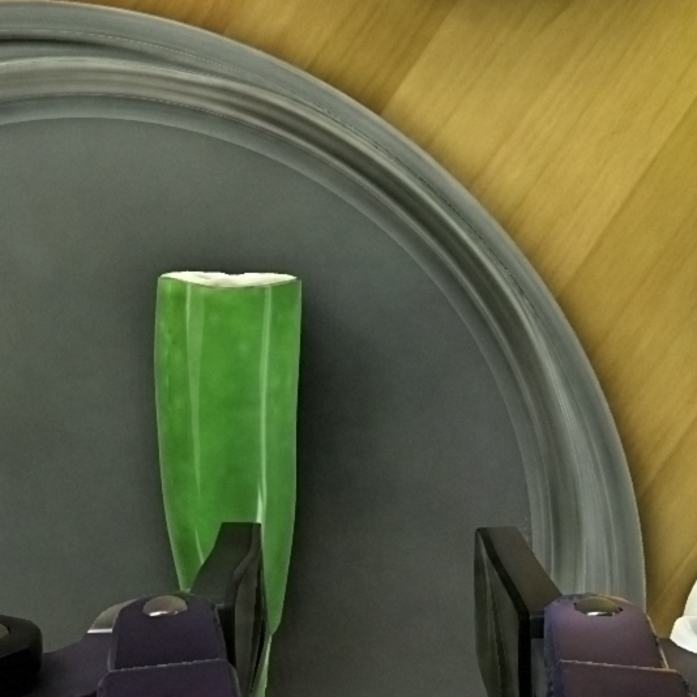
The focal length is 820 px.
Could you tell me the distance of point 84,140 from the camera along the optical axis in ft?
0.827

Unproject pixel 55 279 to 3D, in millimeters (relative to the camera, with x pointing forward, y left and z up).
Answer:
(254, 91, 21)

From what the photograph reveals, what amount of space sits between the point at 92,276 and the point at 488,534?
16.6 cm

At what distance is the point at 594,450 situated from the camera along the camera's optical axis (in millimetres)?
259

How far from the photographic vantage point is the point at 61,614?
10.24 inches

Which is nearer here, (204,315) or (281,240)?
(204,315)

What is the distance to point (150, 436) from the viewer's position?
0.849 feet

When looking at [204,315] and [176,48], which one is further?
[176,48]

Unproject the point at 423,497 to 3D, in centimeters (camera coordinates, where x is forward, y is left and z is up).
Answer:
(26.7, -2.4, -4.8)

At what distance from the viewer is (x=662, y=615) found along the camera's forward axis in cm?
27.8

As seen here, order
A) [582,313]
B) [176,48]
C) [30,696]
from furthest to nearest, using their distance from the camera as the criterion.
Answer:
[582,313] → [176,48] → [30,696]

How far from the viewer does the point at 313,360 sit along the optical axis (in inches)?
10.29

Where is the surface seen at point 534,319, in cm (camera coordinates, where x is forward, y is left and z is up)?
(25.5, -5.7, 0.9)

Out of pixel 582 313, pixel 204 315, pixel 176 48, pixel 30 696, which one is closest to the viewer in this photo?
pixel 30 696

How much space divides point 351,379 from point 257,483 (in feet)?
0.175

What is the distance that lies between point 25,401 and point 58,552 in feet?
0.161

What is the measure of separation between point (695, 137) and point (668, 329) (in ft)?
0.205

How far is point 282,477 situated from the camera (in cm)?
23.1

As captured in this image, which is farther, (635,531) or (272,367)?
(635,531)

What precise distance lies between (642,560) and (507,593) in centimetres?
17.1

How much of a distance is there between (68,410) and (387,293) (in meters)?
0.107

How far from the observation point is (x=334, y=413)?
10.35 inches

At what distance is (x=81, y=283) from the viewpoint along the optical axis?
25.4 cm
